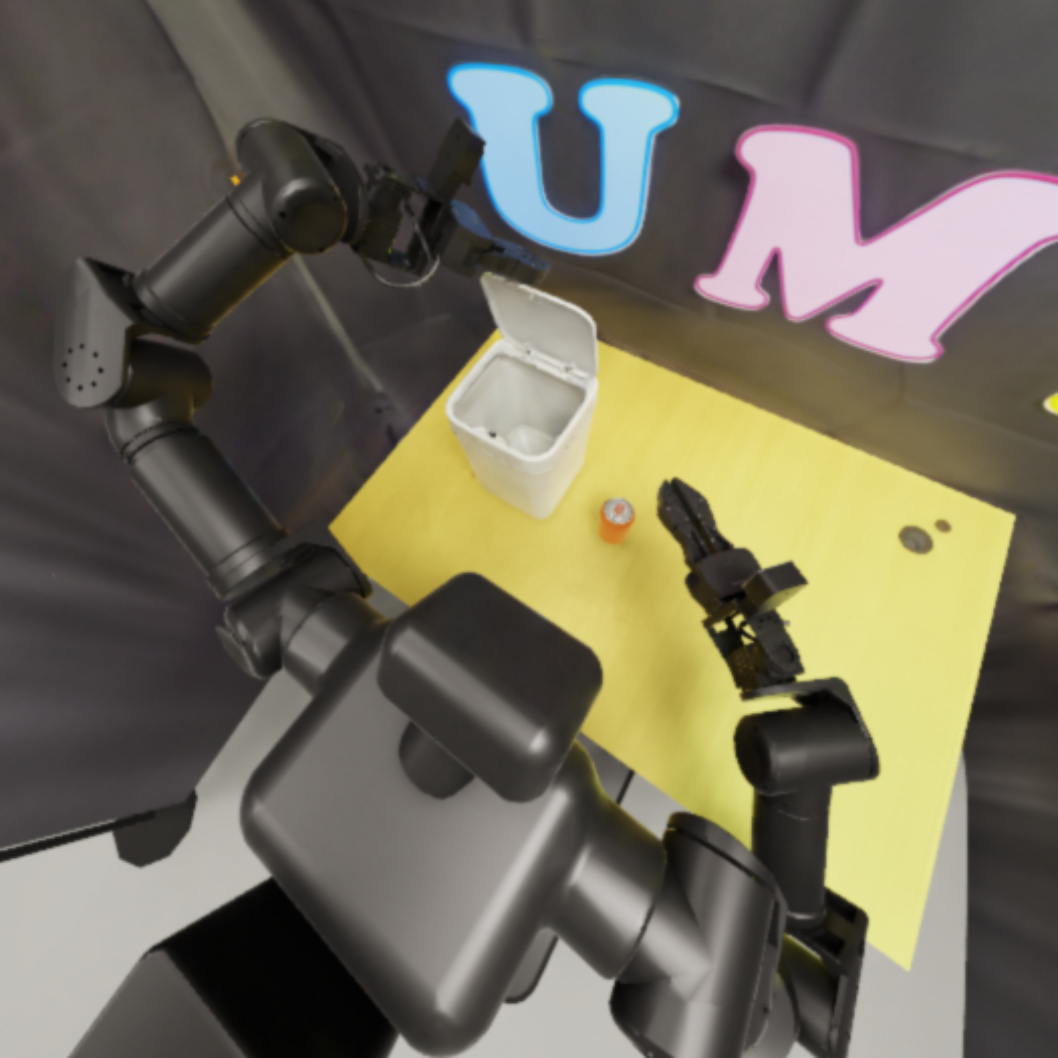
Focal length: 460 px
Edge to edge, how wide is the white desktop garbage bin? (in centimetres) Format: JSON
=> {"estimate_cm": 24.1}
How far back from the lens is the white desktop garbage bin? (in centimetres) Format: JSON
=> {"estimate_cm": 109.4}
